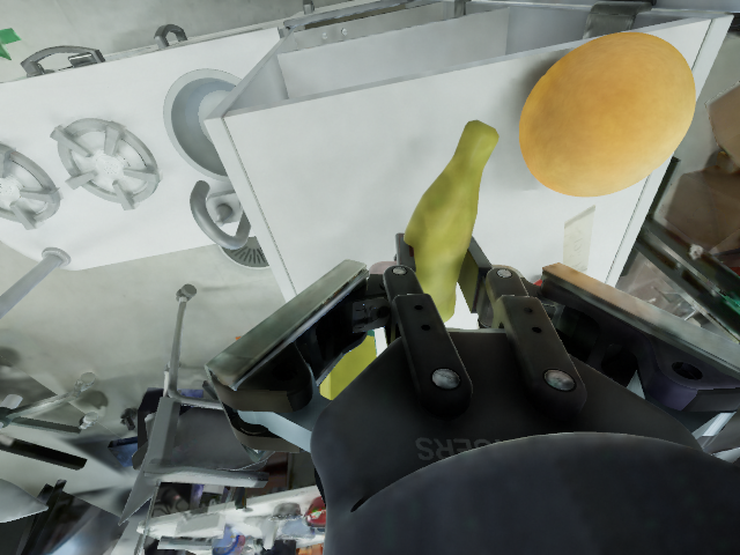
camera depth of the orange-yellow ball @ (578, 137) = 13.2 cm
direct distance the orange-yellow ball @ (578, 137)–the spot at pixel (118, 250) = 74.3 cm
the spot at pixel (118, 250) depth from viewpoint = 62.9 cm
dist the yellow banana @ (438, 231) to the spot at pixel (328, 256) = 10.1 cm
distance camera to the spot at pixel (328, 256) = 22.3 cm
